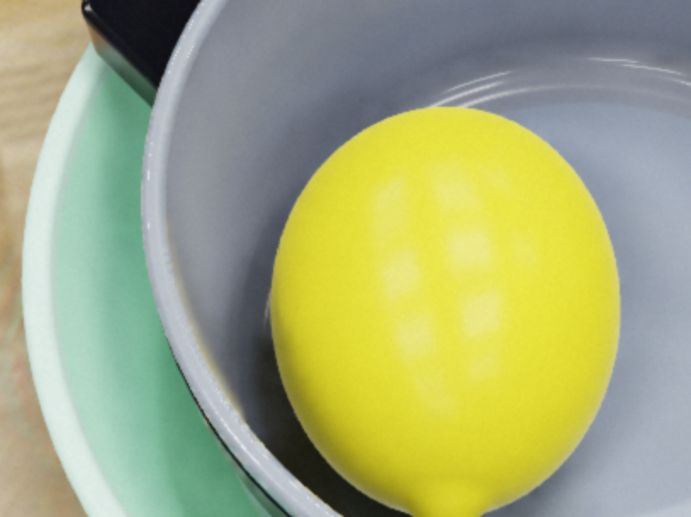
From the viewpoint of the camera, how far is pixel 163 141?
201 millimetres

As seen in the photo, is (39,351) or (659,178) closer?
(39,351)

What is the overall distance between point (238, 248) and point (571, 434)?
0.06 m

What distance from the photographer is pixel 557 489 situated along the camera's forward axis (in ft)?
0.77

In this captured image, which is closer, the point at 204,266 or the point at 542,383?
the point at 542,383

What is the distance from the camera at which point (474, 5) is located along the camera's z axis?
0.844ft

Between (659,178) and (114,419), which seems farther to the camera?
(659,178)

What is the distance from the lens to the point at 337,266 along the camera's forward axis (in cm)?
20.5

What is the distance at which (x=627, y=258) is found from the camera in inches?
9.97

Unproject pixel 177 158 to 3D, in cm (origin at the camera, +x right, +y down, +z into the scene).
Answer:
(-2.2, -1.3, 20.6)

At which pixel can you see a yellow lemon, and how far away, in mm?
[386,350], 199 mm

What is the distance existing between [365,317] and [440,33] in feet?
0.25

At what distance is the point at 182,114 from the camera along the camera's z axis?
207 mm

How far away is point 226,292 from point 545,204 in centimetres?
5.6

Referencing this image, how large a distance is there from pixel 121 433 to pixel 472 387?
0.179 feet

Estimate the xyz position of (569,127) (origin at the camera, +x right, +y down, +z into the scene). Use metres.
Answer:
(0.038, -0.022, 0.266)

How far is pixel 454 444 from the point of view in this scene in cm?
20.0

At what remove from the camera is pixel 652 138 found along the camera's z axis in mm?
264
